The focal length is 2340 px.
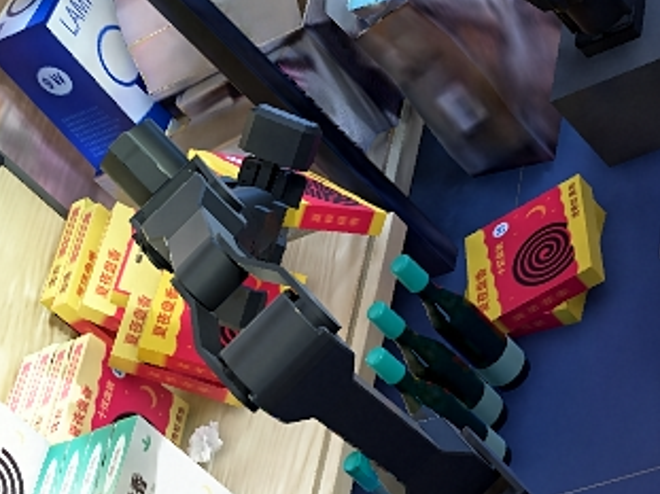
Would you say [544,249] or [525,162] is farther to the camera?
[525,162]

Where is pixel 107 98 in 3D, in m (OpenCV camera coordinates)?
(-0.224, -0.150, 2.367)

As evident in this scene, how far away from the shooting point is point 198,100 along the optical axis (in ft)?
7.745

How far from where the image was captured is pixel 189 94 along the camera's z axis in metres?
2.365

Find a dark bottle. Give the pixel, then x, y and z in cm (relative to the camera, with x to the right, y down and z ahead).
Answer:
[465,319], at (12.3, 6.5, 211.9)

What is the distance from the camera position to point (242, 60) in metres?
2.168

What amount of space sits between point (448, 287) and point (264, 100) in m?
0.286

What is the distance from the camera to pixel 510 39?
2349 mm

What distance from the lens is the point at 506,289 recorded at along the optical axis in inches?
86.53

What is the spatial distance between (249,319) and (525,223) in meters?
0.378

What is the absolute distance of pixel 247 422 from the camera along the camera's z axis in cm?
222.2

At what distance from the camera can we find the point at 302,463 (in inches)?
83.78

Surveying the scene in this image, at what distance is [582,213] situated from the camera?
7.199 ft

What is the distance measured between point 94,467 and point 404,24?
0.533 m

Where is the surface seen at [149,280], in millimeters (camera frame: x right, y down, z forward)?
(-174, 33, 2273)

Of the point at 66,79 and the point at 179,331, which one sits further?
the point at 66,79

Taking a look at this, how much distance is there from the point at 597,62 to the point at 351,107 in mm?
274

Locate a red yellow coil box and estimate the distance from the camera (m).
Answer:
(563, 223), 2.203 m
